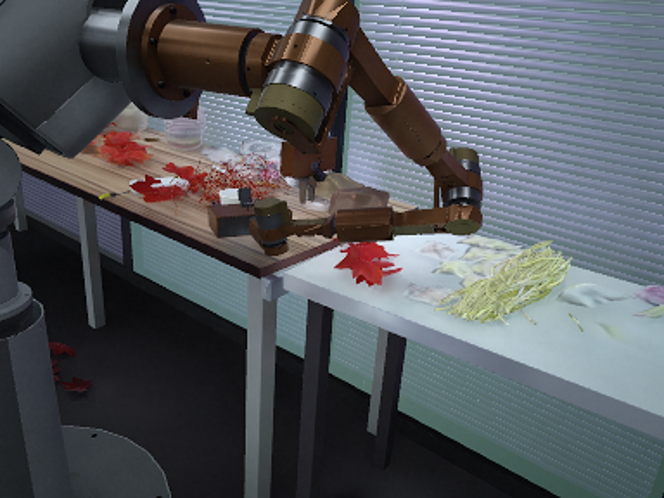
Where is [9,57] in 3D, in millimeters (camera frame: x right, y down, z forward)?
(-397, -235, 733)

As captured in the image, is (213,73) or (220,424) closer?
(213,73)

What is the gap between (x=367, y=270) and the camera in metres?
1.15

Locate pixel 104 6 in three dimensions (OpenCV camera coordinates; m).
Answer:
(-0.310, -0.331, 0.809)

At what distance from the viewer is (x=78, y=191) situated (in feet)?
5.11

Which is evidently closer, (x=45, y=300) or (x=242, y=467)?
(x=242, y=467)

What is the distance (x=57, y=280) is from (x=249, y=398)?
1733 mm

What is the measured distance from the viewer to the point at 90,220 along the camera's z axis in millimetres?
2176

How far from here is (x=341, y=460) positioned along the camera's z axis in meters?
1.75

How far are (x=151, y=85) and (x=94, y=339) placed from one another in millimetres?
1764

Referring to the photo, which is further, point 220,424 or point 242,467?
point 220,424

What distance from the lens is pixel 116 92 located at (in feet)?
2.66

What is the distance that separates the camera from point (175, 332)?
7.695ft

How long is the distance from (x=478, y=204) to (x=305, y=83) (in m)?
0.44

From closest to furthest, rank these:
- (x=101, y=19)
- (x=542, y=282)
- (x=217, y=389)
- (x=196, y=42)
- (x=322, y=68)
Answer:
(x=322, y=68), (x=196, y=42), (x=101, y=19), (x=542, y=282), (x=217, y=389)

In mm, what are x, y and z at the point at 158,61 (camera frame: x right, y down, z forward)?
(-211, -228, 722)

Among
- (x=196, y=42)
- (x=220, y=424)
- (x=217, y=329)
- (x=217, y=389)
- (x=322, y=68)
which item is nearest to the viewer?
(x=322, y=68)

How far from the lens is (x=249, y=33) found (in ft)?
2.25

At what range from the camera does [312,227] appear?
102.1 centimetres

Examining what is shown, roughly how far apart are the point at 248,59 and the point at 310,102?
0.10 m

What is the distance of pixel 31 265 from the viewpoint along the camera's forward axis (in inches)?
110.94

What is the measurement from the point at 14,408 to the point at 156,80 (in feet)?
1.83

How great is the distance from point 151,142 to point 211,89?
1449 millimetres
